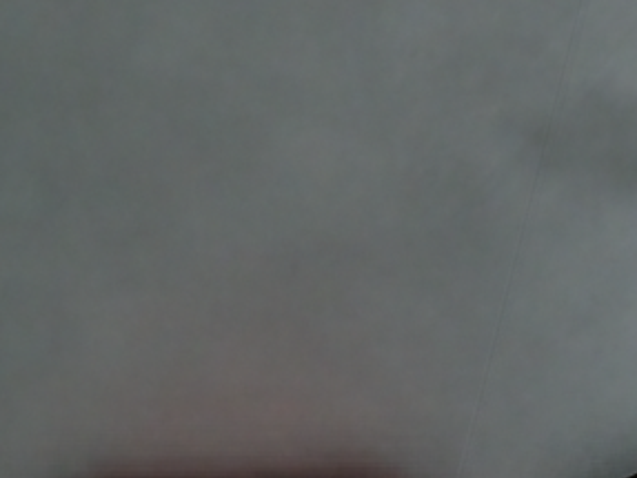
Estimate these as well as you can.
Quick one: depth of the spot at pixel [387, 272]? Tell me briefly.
Around 142 mm.
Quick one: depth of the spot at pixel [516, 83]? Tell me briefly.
Around 144 mm.
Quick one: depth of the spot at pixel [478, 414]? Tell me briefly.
Around 139 mm.
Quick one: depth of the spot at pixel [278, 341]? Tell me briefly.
Around 142 mm.
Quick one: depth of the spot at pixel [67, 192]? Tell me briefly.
Around 147 mm.
